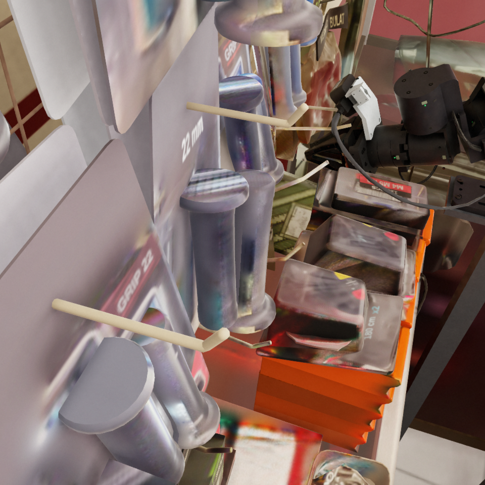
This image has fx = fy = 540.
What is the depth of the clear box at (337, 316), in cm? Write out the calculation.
Physical size ≈ 10.0 cm
Edge pixels: (323, 365), (350, 276)
Apparent size = √((350 − 323)² + (365 − 276)²) = 93 px
Distance from the camera = focal length × physical size ÷ apparent size = 540 × 10.0 ÷ 93 = 58.1 cm
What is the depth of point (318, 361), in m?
0.568
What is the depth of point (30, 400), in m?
0.218
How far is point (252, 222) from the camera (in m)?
0.392
